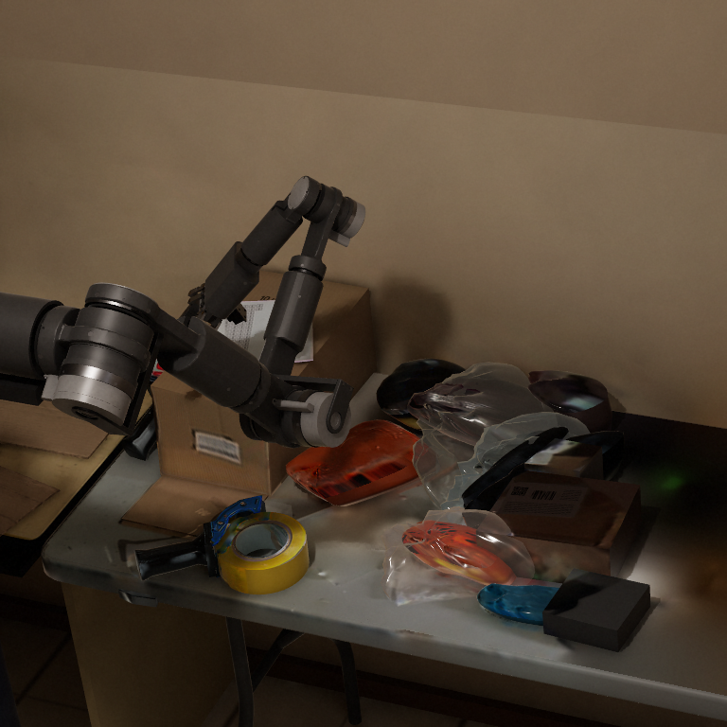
measured depth of the labelled cardboard box near <586, 518>: 3.27 meters
the spot at <349, 686> or the dark grey box near <580, 614> farther away: the spot at <349, 686>
the tape gun near <242, 537> observed depth: 3.37 meters
range delta the spot at <215, 432> minus the spot at <247, 407>: 0.48 meters
the spot at <147, 332> camera depth: 2.82 meters
the spot at <509, 50> depth (from camera): 3.36 meters
lens-to-spot at <87, 36> distance: 3.67 meters
the spot at <215, 37> camera distance: 3.57 meters
